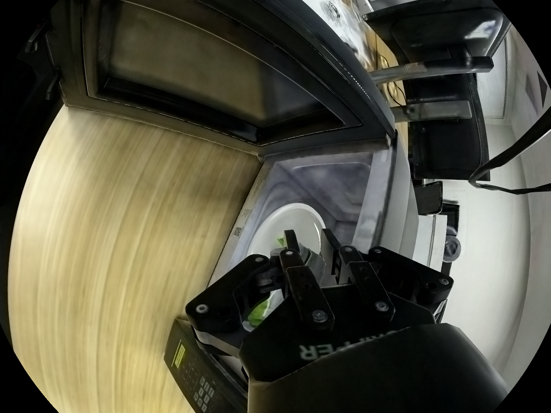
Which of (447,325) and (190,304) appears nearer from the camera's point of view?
(447,325)

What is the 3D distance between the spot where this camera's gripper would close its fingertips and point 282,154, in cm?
21.8

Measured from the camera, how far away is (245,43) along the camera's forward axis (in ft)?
0.337

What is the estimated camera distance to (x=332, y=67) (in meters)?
0.118

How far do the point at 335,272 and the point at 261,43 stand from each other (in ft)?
0.521

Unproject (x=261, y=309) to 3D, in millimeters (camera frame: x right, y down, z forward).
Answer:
(-22, 167, 308)

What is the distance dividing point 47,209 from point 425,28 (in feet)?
2.344

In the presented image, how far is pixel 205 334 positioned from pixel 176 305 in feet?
0.916

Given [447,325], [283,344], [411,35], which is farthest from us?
[411,35]

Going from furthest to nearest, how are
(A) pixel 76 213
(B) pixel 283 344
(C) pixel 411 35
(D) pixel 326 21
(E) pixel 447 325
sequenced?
(D) pixel 326 21, (C) pixel 411 35, (A) pixel 76 213, (B) pixel 283 344, (E) pixel 447 325

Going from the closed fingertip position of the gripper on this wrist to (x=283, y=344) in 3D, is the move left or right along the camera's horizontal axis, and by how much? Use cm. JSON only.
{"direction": "left", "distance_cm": 2.3}

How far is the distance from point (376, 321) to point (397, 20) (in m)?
0.493

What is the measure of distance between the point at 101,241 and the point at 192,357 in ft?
0.656

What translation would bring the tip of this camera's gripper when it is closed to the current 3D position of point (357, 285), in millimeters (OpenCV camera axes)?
(10, 7, -87)

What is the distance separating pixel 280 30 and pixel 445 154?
33.34 inches

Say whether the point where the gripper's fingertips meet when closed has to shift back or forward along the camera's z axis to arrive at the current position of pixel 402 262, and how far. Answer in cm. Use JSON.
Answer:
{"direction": "back", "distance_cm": 6.8}

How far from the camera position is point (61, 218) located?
0.166 meters

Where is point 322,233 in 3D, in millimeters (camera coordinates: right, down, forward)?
(38, 22, 162)

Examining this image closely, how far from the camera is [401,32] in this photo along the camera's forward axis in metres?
0.268

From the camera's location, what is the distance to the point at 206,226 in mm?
328

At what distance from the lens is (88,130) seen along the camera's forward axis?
0.604ft

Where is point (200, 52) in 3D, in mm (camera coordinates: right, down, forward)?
(-65, -133, 135)

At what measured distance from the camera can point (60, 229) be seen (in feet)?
0.541

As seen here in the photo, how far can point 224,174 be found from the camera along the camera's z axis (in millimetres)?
346

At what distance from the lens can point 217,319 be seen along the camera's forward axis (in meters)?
0.070

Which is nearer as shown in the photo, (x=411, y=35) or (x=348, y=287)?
(x=348, y=287)
